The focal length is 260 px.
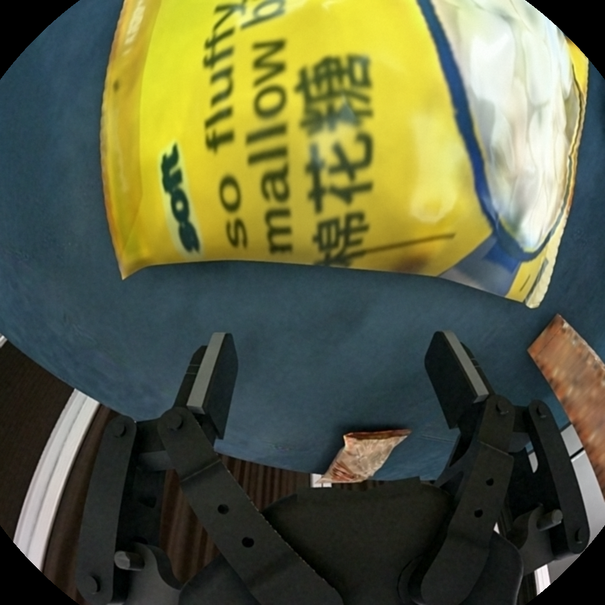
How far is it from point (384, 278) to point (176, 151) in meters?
0.110

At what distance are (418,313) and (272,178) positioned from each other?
118 millimetres

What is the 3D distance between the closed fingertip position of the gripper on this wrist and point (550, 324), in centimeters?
20.4

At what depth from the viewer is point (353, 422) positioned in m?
0.218

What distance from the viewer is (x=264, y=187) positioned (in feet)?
0.215

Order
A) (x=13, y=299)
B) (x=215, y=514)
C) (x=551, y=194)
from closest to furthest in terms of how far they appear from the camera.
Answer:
(x=215, y=514) < (x=551, y=194) < (x=13, y=299)

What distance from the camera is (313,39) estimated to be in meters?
0.035

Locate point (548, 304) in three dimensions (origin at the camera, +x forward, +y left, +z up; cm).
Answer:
(14.0, -19.6, -0.2)

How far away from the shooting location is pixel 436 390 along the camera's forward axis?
9.6 cm

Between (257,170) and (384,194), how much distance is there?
35mm

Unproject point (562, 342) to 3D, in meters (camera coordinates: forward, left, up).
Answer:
(0.134, -0.214, -0.033)

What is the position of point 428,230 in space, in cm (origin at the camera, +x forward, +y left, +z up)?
(7.2, -3.9, 2.2)

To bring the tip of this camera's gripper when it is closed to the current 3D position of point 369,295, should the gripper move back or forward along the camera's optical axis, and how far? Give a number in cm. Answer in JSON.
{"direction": "forward", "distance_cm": 2.5}

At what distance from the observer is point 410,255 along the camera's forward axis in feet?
0.275

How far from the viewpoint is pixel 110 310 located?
5.58 inches

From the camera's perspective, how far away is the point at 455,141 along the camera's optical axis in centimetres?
4.9

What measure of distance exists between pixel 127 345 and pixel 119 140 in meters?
0.144

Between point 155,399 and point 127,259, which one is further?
point 155,399

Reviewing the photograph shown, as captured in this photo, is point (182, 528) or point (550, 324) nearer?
point (550, 324)

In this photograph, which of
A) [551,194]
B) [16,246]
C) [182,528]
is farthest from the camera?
[182,528]

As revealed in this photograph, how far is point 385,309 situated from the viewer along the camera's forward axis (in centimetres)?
14.1

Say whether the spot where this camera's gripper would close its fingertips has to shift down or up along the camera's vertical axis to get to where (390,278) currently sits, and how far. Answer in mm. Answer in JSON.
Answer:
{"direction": "up", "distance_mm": 29}

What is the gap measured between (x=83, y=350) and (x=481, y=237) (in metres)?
0.278

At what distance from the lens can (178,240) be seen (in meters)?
0.088

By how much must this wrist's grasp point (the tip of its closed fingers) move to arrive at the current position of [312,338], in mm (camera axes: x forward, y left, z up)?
(43, 8, -5)

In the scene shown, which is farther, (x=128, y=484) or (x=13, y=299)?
(x=13, y=299)

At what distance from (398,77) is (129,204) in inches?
4.06
